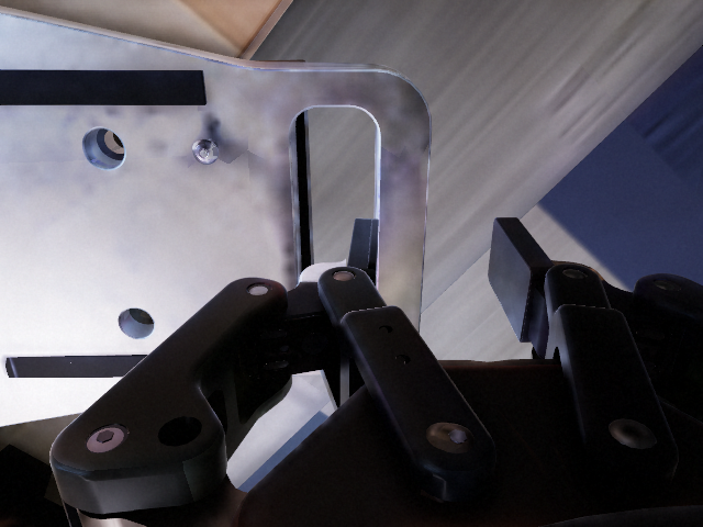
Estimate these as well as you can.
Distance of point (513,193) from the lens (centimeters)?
99.1
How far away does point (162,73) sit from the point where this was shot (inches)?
7.2
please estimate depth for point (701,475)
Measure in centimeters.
7.7
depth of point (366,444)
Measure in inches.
3.2
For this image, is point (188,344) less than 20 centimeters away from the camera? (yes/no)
yes
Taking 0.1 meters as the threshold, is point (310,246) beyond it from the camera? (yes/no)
yes
